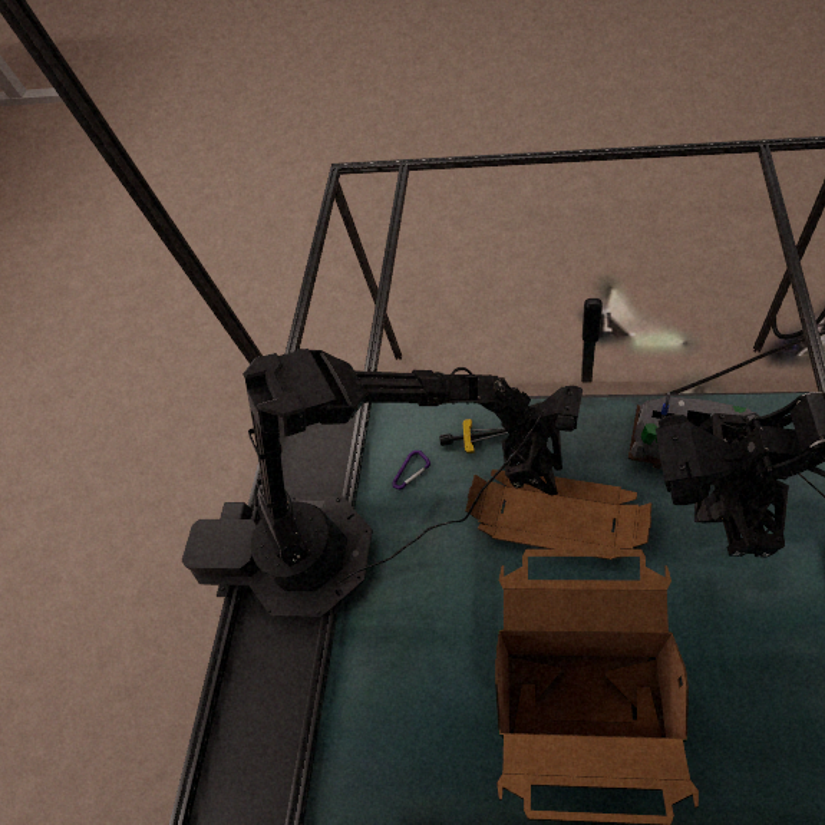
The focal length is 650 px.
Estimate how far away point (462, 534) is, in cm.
109.8
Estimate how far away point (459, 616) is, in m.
1.028
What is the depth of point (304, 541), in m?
0.998
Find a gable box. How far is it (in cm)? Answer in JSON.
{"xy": [573, 732], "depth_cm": 92.2}
